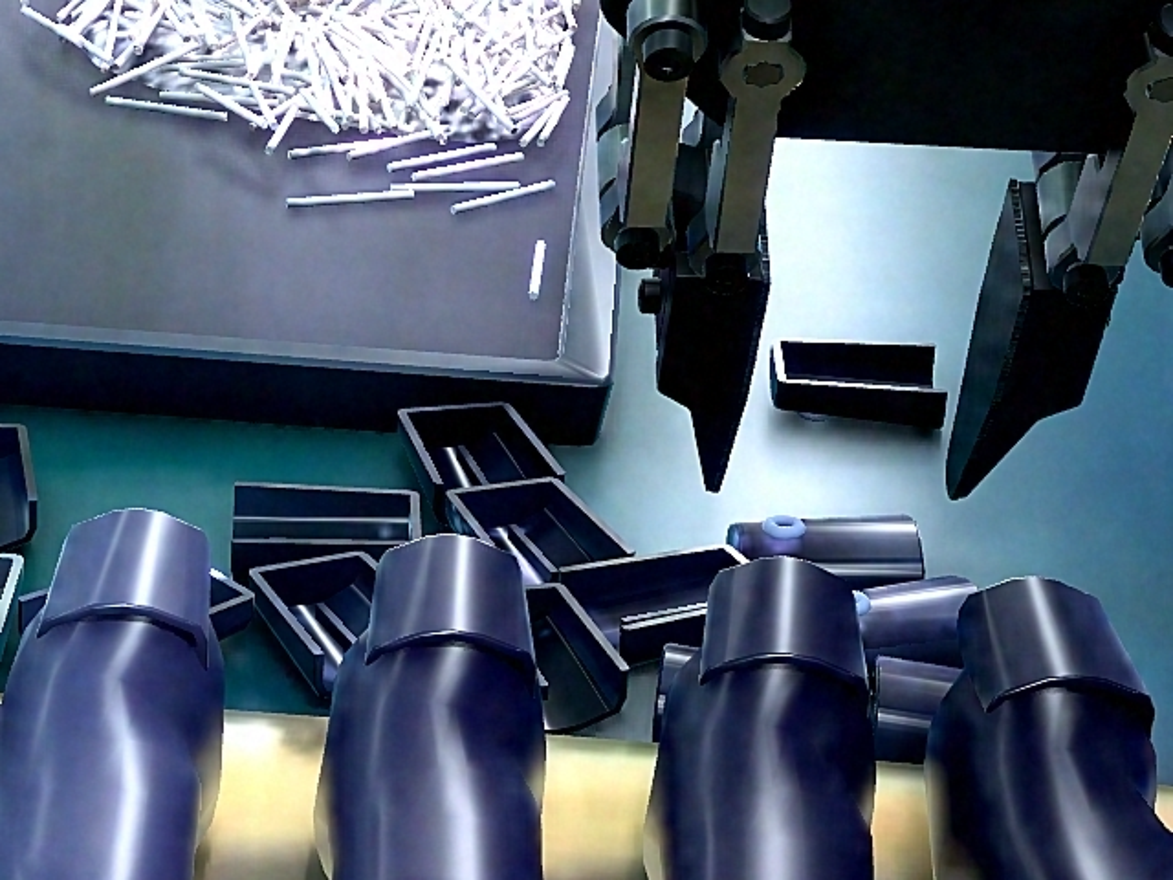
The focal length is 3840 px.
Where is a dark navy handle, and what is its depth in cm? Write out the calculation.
Location: (748, 794)
Edges: (662, 717), (870, 717)
Size in the image = 870 - 662 = 208 px
Physical size ~ 2.6 cm
Distance = focal length * physical size / size in the image = 3840 * 2.6 / 208 = 48.0 cm
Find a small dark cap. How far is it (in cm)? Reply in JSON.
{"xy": [867, 384], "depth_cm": 64.8}
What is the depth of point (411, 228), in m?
0.703
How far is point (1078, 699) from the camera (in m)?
0.466
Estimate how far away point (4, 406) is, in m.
0.627
